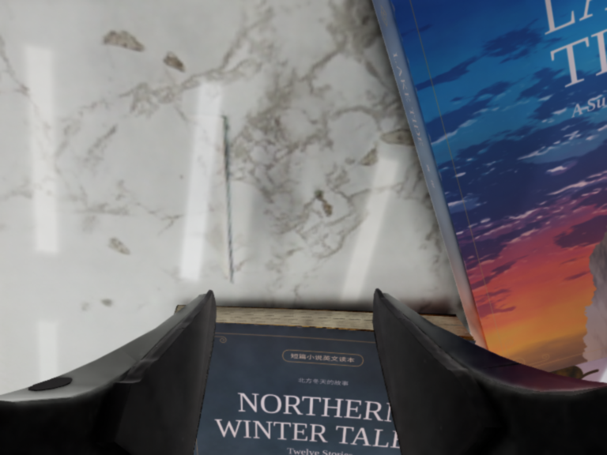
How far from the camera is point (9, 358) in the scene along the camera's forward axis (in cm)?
21.2

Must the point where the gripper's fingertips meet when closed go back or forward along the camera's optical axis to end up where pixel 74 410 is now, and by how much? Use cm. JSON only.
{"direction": "back", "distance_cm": 8.2}

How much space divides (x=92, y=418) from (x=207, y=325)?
71 mm

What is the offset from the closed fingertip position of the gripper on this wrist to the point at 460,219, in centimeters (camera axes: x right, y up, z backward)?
(6.8, 2.6, -1.6)

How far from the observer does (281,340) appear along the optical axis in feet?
0.62

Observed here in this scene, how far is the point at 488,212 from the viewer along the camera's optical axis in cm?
15.7

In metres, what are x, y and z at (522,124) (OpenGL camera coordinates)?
(0.082, 0.039, -0.144)

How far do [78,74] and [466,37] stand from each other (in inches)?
6.01

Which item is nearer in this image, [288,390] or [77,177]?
[77,177]

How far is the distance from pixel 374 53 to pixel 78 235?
0.523 feet

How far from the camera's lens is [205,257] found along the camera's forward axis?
0.627 ft

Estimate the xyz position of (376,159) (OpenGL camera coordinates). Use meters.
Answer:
(0.033, 0.031, -0.174)

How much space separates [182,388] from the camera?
4.14 inches

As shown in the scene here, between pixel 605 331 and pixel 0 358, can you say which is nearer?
pixel 605 331

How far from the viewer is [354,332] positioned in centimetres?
18.5

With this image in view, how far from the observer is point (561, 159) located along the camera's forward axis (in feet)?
0.49

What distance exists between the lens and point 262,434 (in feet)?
0.70

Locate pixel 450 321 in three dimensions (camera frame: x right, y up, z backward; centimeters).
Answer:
(7.4, -4.7, -19.4)

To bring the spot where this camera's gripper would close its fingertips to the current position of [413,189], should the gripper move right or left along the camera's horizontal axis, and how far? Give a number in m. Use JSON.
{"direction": "right", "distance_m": 0.055}

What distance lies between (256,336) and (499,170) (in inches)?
5.16

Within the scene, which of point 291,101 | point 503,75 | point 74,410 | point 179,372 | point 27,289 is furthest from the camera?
point 27,289

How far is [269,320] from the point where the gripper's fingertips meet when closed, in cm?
5.6

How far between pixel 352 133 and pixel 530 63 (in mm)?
70

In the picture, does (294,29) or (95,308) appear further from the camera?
(95,308)

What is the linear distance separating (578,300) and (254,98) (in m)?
0.17

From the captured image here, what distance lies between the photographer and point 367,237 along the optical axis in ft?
0.62

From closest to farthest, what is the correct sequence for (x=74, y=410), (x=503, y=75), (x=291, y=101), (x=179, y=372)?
(x=74, y=410)
(x=179, y=372)
(x=503, y=75)
(x=291, y=101)
